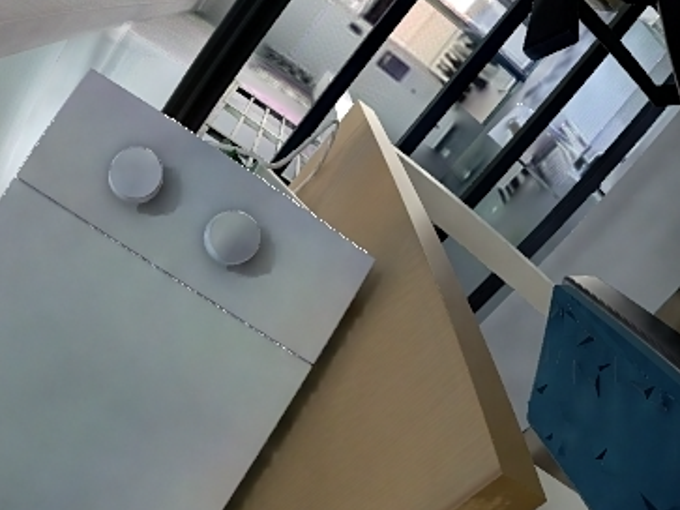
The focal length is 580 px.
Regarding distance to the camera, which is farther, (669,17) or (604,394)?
(669,17)

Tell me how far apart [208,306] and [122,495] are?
0.149 m

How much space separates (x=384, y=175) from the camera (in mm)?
589

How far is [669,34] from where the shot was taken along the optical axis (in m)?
0.778

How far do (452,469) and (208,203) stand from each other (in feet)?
0.782

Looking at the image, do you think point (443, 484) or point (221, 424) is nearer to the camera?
point (443, 484)

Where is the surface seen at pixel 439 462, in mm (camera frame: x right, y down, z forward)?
(49, 97, 259)

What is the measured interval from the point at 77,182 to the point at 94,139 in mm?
32

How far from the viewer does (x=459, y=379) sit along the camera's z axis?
28.6 cm

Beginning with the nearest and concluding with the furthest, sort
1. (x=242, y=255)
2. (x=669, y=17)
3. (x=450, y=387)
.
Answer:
(x=450, y=387) → (x=242, y=255) → (x=669, y=17)

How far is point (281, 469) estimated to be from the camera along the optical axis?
38.7 cm

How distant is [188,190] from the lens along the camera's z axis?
0.380 meters

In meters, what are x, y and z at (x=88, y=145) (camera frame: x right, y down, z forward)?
(-0.166, -0.077, 0.356)

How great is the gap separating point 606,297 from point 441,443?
0.215m

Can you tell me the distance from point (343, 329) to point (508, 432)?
0.206 m

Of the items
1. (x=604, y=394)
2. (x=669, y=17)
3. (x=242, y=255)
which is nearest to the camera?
(x=604, y=394)

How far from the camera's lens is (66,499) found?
1.119 feet

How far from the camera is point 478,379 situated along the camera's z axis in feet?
0.935

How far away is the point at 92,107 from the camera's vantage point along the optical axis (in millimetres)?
357

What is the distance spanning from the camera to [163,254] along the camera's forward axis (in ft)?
1.224

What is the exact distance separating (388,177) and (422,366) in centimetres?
28.9

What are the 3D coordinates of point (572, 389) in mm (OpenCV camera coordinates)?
(31, 17, 70)

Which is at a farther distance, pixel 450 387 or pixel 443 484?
pixel 450 387
